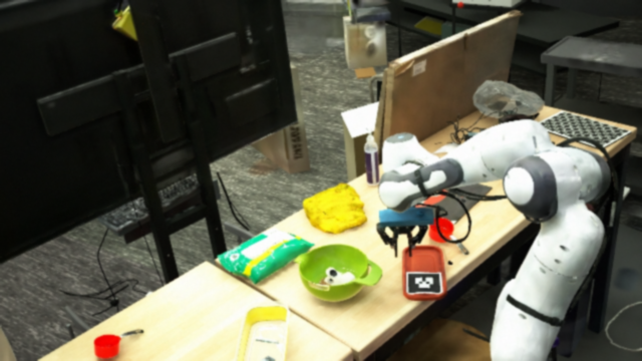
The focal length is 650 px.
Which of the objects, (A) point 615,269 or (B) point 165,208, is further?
(A) point 615,269

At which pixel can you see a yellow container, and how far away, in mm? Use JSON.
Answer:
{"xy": [254, 325], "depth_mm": 1652}

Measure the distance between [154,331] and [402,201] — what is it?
0.740 meters

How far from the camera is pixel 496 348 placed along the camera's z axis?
48.90 inches

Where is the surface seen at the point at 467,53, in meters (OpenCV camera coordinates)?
(0.561, -0.485, 2.465)

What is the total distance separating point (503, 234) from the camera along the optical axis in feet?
6.273

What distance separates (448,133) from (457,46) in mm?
344

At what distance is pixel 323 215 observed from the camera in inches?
80.62

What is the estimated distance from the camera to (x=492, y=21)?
2515mm

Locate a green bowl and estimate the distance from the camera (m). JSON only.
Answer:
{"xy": [330, 254], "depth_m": 1.805}

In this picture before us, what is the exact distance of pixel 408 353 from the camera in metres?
1.959

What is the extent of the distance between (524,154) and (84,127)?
1.731 metres

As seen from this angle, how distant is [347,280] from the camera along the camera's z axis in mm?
1735

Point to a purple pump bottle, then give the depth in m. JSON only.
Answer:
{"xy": [371, 153], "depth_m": 2.175}

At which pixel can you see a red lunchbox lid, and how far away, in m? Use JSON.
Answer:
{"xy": [420, 276], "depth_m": 1.772}

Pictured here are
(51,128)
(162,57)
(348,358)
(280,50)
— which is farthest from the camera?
(280,50)

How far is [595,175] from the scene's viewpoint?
3.873ft

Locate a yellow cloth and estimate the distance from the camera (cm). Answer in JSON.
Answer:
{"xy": [338, 219], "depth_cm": 203.8}

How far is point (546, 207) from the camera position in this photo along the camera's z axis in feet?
3.728

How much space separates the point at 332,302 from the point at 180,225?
4.022 ft

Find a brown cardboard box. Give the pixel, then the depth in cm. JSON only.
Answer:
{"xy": [428, 94], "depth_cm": 240.2}

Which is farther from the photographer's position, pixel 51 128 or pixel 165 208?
pixel 165 208

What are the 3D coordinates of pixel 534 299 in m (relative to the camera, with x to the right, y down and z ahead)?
(0.402, 0.224, 1.217)
